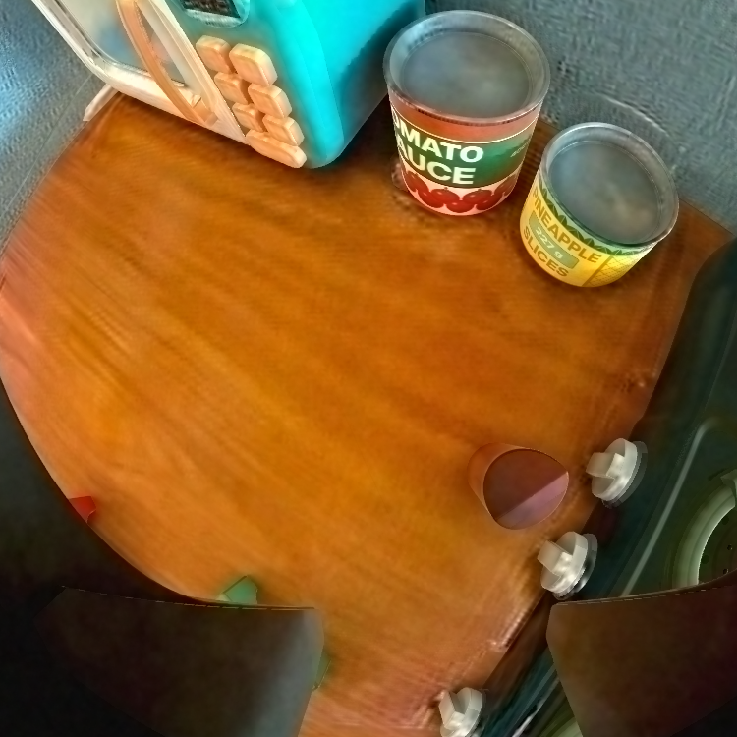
The distance from the yellow pineapple can @ x=593, y=182 to the tomato can @ x=452, y=92 is 73mm.
The distance from the spot at x=573, y=468 to the dark red cylinder @ x=535, y=489 is 86mm.
The distance from the spot at x=543, y=447 to the stove knob @ x=563, y=559 is 57mm.
